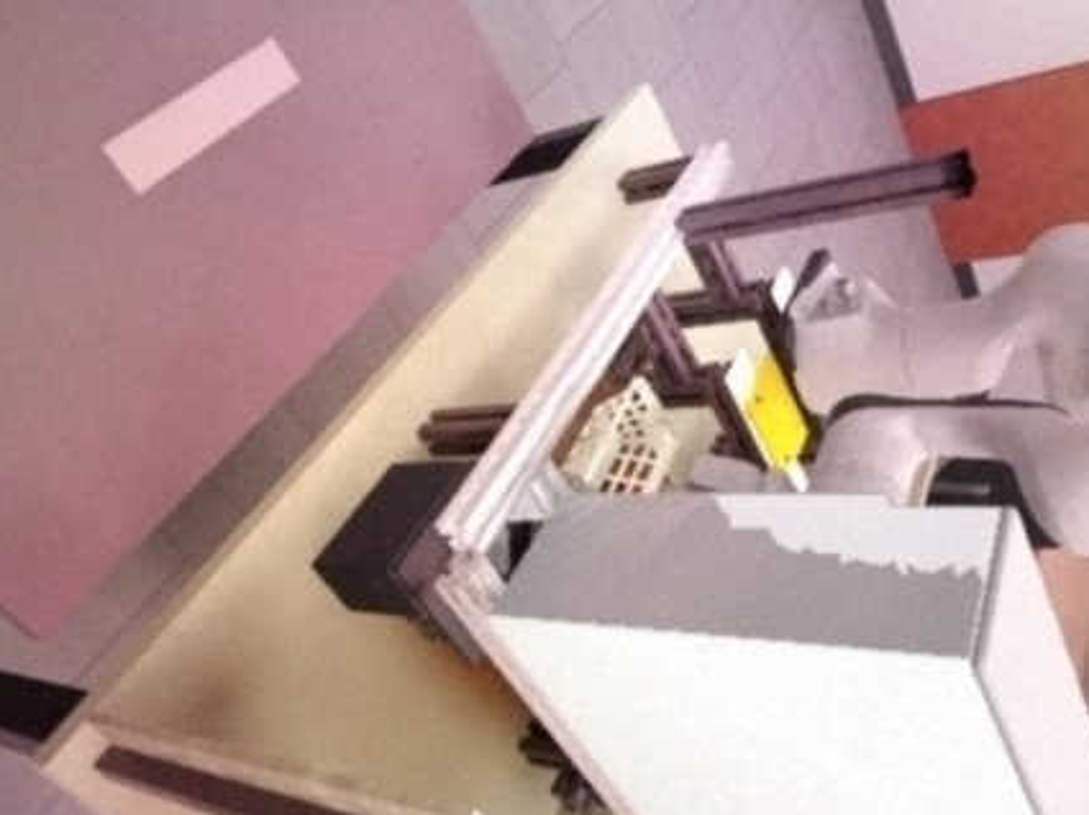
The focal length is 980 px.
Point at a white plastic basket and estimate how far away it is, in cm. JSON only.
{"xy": [575, 467], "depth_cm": 105.7}
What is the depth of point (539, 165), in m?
1.599
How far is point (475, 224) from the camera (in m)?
2.216
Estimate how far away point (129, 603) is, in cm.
151.1
